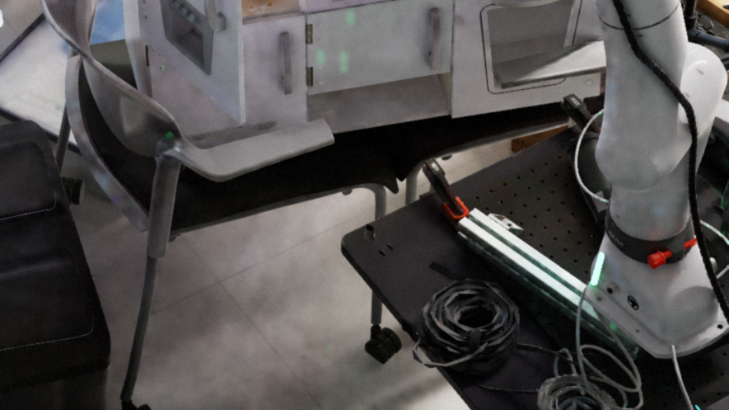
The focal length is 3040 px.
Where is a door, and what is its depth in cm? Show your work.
Pixel: (421, 21)
Edges: (306, 53), (452, 31)
Span in the image = √((452 - 306)² + (53 - 31)²) = 148 px
Actual span ≈ 24.0 cm
Depth = focal length × actual span / span in the image = 3040 × 24.0 / 148 = 493.0 cm
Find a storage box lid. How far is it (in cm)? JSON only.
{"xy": [5, 213], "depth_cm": 520.4}
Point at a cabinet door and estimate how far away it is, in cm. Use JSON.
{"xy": [209, 25], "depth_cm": 451.8}
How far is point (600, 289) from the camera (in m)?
4.355
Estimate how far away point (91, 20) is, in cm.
512.7
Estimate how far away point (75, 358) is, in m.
4.978
